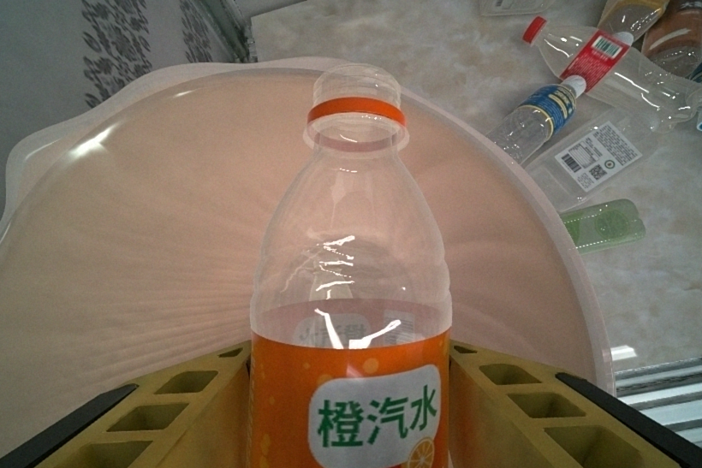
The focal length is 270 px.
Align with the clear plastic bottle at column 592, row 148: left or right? Right!
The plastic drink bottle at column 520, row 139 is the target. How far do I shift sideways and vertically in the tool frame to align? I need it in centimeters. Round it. Move the gripper 22 cm to the right and 5 cm up.
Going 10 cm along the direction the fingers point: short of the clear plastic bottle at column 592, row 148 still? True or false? true
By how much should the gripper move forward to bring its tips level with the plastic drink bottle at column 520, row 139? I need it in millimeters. 289 mm forward.
